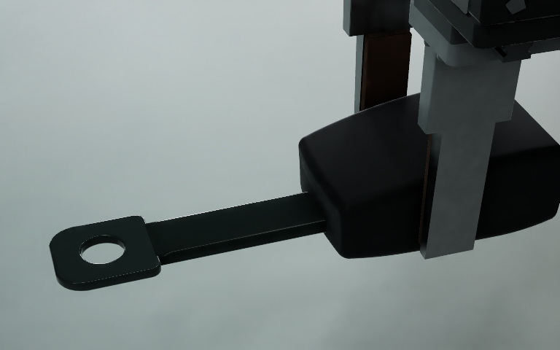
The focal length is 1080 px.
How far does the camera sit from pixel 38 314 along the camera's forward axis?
0.385 m

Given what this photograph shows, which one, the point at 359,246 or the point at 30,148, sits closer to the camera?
the point at 359,246

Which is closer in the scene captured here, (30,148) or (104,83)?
(30,148)

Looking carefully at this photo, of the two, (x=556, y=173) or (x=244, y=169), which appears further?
(x=244, y=169)

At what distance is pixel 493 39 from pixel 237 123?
260 millimetres

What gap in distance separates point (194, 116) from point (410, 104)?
16.3cm

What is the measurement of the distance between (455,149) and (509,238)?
0.129m

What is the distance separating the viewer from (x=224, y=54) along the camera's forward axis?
0.542 m

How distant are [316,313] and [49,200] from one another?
0.415 feet

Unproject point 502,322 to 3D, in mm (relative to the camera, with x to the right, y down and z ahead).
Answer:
(79, 52, 383)

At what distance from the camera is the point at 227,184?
0.451 meters

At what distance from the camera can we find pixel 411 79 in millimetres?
522

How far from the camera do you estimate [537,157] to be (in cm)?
32.8

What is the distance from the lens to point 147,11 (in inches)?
22.85

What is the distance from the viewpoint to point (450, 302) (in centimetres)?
39.2

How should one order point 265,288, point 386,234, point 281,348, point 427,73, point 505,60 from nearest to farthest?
point 505,60, point 427,73, point 386,234, point 281,348, point 265,288

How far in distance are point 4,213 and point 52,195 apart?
0.021 m

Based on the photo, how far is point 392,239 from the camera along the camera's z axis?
32.9 centimetres

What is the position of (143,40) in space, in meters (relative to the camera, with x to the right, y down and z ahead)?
(-0.070, -0.069, 0.553)

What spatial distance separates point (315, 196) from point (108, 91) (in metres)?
0.198

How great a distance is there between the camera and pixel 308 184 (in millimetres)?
348

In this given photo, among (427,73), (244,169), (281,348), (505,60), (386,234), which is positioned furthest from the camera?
(244,169)

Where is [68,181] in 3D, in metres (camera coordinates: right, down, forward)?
(-0.088, 0.003, 0.452)
